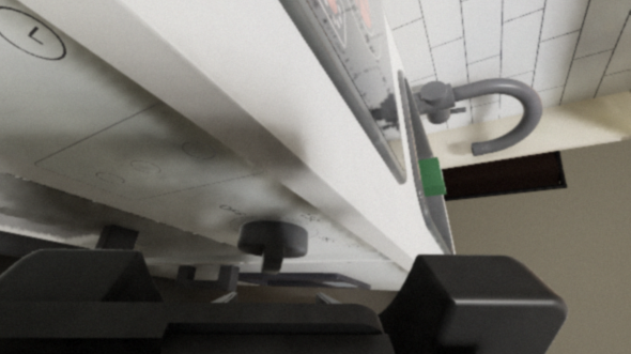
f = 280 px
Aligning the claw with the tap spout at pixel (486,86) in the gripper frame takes 261 millimetres right and 73 millimetres up.
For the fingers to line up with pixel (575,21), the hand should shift 328 millimetres right.
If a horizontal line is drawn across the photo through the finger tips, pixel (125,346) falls below it.
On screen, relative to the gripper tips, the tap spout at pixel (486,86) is higher.
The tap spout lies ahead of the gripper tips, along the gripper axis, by 244 millimetres.
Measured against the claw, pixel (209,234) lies left.
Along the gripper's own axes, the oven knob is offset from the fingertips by 1 millimetre right, 38 millimetres up and 7 millimetres forward.
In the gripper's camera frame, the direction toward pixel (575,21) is up.
